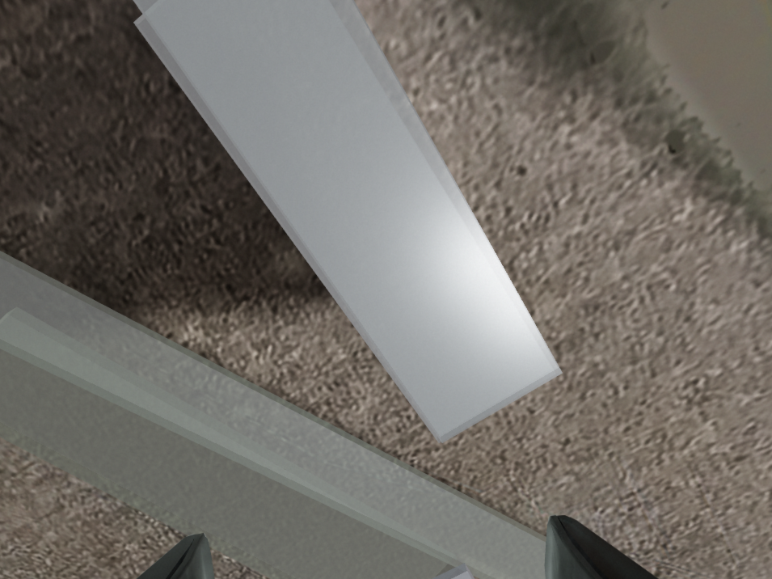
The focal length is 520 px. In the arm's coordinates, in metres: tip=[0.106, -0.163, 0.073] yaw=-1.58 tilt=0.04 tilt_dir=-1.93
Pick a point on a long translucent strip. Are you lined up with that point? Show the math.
Long translucent strip: pixel (120, 375)
Where the gripper would land: (355, 348)
Gap right in the image ~ -0.066 m
Gap up in the image ~ 0.001 m
Image right, in the arm's axes = (cos(yaw), sin(yaw)) = (cos(-1.58), sin(-1.58)) = (-0.009, -1.000)
Image up, in the arm's axes = (-sin(yaw), cos(yaw)) = (1.000, -0.009)
Move = gap right * image right + gap up * image up = -0.066 * (-0.009, -1.000) + 0.001 * (1.000, -0.009) = (0.002, 0.066) m
Target = tip + move = (0.106, -0.163) + (0.002, 0.066) = (0.108, -0.097) m
Distance to move = sqrt(0.002**2 + 0.066**2) = 0.066 m
Lined up (within 0.02 m)? 0.066 >= 0.02, so no
